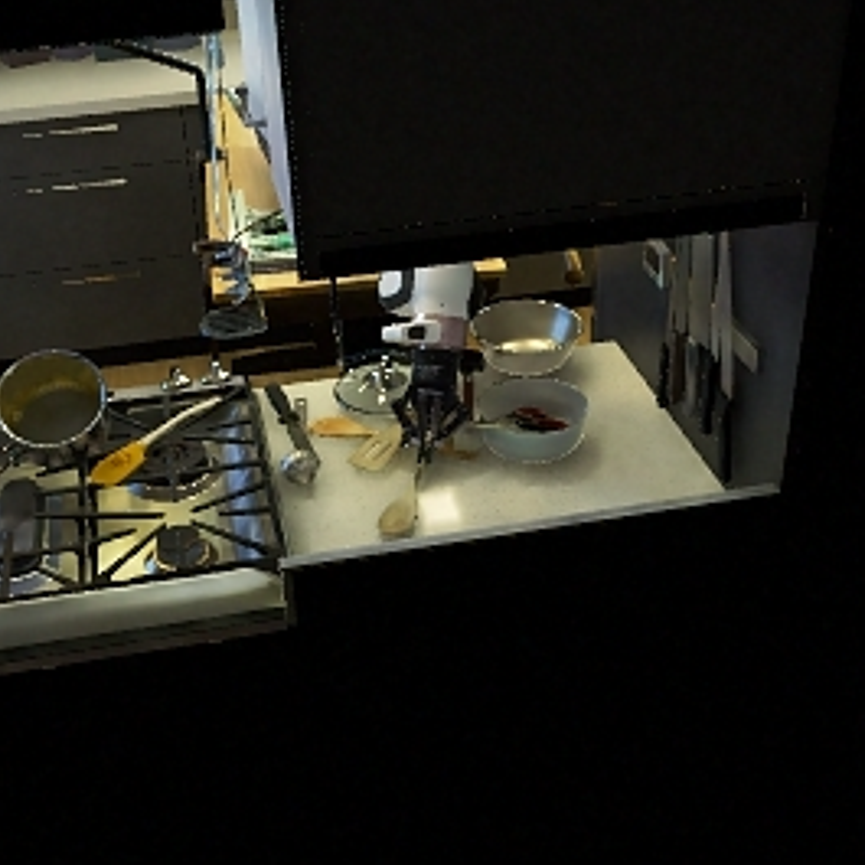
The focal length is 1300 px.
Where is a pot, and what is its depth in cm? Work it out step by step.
Location: (44, 432)
Opposite edges: (3, 378), (39, 466)
Size in the image = √((39 - 3)² + (466 - 378)²) = 95 px
True size ≈ 14.7 cm
Depth = focal length · true size / size in the image = 1300 · 14.7 / 95 = 201.2 cm
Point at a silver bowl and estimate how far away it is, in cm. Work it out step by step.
Location: (504, 324)
Opposite edges: (477, 337), (576, 337)
Size in the image = 576 - 477 = 99 px
True size ≈ 17.7 cm
Depth = focal length · true size / size in the image = 1300 · 17.7 / 99 = 232.4 cm
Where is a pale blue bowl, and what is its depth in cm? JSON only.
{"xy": [530, 396], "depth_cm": 214.1}
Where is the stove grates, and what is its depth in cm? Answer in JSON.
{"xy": [266, 550], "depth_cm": 179.6}
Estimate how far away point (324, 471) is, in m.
2.042
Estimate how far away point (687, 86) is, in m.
1.425
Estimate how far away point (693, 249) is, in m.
1.917
